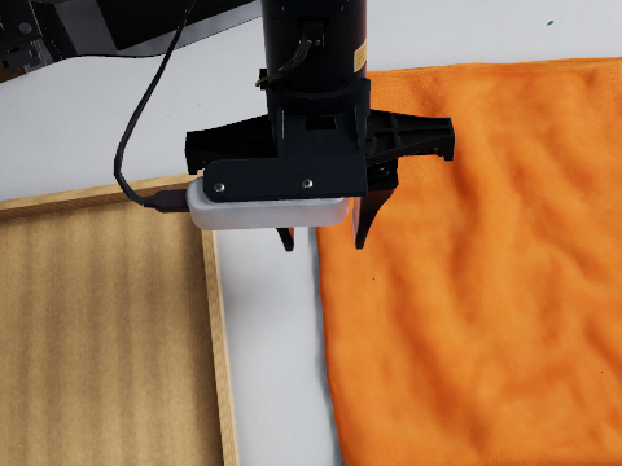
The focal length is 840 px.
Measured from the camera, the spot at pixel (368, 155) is 19.6 inches away.
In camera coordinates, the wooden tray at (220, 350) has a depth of 23.2 inches.
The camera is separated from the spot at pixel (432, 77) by 27.1 inches.
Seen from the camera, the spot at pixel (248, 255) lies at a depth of 25.4 inches.
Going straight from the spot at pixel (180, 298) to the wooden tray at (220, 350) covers 2.3 inches.
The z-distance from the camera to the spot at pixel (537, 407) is 22.7 inches.
